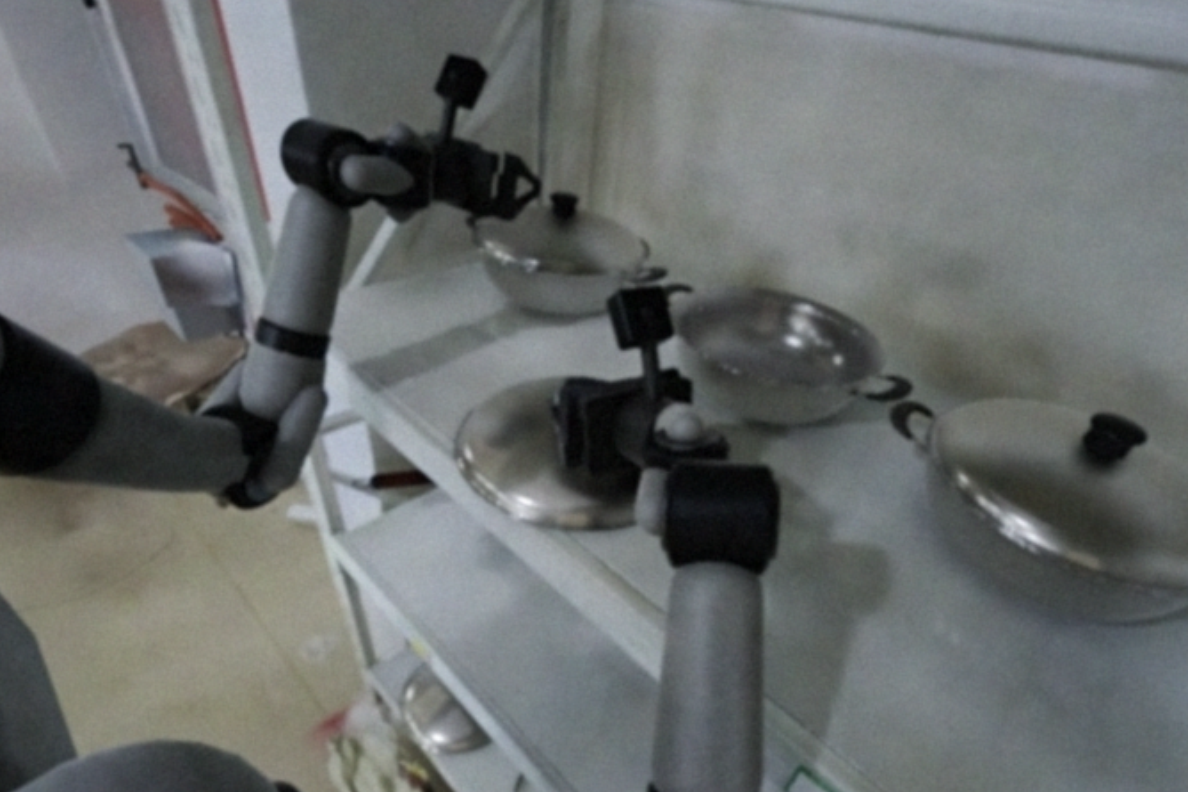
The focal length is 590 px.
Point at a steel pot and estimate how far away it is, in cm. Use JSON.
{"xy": [795, 379], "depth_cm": 76.5}
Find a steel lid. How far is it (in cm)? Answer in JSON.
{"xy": [1110, 468], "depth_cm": 47.9}
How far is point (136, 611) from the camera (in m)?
1.708
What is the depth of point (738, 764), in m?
0.299
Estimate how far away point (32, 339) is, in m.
0.344
